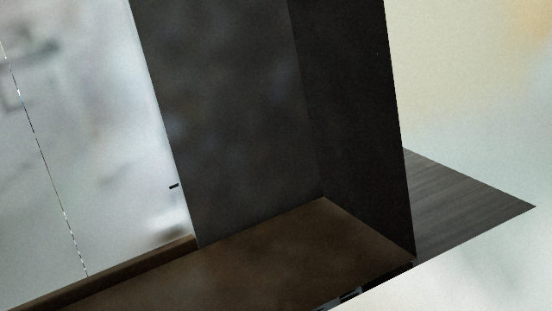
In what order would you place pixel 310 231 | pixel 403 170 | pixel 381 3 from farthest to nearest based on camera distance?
pixel 310 231, pixel 403 170, pixel 381 3

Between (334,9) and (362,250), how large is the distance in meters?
1.086

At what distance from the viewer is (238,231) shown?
11.008ft

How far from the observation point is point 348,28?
8.818ft

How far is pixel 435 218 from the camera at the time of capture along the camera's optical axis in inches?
125.18

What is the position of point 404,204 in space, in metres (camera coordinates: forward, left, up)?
(2.784, -0.548, -0.209)

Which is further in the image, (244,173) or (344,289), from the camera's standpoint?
(244,173)

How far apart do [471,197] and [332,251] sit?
32.02 inches

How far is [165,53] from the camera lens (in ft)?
9.574

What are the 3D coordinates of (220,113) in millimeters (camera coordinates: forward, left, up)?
(3123, 267, 201)

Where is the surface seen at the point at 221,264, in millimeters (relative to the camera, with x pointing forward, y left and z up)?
(3111, 262, -522)

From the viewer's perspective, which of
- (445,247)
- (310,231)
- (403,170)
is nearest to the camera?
(403,170)

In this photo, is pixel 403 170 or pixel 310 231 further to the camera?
pixel 310 231

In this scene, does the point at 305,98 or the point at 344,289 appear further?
the point at 305,98

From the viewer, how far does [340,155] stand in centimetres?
317.3

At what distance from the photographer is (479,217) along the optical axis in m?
3.117

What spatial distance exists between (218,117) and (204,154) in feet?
0.631

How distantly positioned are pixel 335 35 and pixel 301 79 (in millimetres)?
493

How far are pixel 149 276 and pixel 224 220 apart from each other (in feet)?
1.514

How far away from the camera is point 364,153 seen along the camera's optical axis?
2.944 meters

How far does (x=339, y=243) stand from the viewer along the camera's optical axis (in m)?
3.079

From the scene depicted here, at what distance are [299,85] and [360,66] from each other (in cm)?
60.7

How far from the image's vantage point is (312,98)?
3228 mm
